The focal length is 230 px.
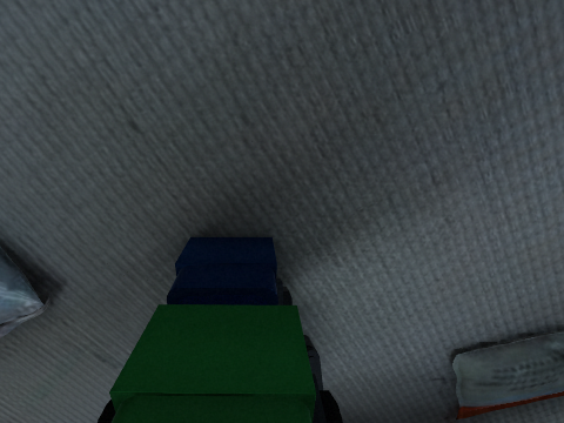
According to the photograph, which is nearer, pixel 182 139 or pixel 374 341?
pixel 182 139

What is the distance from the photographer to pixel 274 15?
130mm

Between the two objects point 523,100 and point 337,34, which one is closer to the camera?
point 337,34

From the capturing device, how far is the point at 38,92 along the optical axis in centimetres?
12.4

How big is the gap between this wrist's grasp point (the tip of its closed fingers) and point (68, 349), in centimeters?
20.3

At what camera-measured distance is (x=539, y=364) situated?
9.22 inches

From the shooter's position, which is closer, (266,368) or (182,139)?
(266,368)

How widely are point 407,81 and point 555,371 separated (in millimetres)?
288

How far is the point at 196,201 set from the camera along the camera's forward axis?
6.31 inches

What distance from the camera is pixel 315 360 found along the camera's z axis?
162 mm

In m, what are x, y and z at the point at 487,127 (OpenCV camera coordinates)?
(0.132, -0.055, 0.169)

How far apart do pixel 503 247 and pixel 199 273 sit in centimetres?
23.4

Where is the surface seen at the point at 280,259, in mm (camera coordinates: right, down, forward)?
(-4, 38, 185)

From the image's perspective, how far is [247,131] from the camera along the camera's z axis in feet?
0.489

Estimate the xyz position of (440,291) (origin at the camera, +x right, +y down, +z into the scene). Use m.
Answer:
(0.131, 0.069, 0.215)

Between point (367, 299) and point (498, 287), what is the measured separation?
0.365 feet

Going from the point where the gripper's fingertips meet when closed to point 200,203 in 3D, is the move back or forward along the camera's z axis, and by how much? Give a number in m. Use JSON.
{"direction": "forward", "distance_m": 0.063}

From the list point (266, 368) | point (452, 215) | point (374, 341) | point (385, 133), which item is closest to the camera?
point (266, 368)

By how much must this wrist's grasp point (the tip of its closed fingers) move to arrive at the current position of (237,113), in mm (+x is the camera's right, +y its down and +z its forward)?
(-4, -141, 46)

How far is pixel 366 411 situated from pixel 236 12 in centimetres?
37.4

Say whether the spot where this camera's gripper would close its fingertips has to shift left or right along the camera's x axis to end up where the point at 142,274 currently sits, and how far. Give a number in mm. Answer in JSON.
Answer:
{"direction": "left", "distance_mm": 89}

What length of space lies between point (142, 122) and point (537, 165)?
270 mm

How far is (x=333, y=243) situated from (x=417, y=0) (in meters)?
0.155

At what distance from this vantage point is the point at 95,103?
13.1cm

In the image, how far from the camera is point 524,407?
0.934 ft

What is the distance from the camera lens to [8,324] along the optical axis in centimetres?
16.0

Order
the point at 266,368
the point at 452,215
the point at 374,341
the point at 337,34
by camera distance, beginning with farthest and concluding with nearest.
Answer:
the point at 374,341, the point at 452,215, the point at 337,34, the point at 266,368
